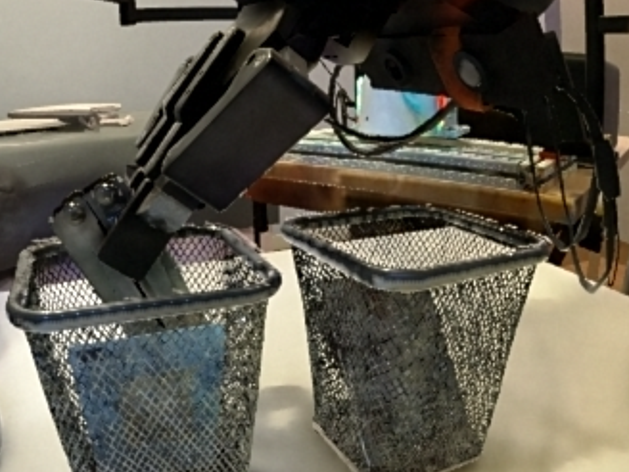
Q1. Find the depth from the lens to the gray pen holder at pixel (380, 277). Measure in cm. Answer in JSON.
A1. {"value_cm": 19.7}

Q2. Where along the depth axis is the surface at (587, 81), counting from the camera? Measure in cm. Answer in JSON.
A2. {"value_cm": 92.6}

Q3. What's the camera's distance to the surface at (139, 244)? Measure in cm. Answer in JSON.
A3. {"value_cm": 21.5}

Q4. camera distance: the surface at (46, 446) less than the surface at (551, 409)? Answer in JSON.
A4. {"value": true}

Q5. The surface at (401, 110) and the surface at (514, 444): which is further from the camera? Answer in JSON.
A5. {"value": "surface at (401, 110)"}

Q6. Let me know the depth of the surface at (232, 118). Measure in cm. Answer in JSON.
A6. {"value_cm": 17.5}

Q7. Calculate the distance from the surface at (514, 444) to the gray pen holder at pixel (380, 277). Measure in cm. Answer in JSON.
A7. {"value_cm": 14.9}

